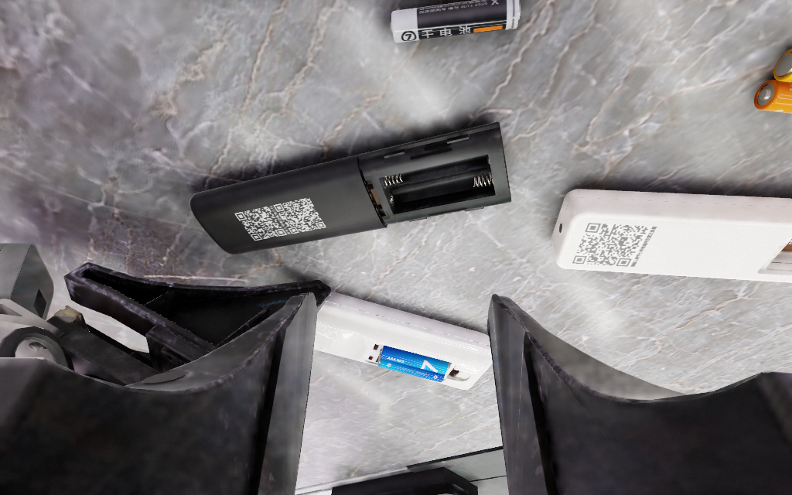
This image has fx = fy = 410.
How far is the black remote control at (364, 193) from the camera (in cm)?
19.7
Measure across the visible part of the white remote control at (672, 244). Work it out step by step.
True size ≈ 3.9 cm
Edge pixels: (671, 275), (674, 193)
Apparent size = √((674 - 671)² + (275 - 193)²) = 82 px
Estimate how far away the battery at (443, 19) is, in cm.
13.5
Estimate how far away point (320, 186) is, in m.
0.182
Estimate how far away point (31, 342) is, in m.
0.186
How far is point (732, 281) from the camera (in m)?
0.218
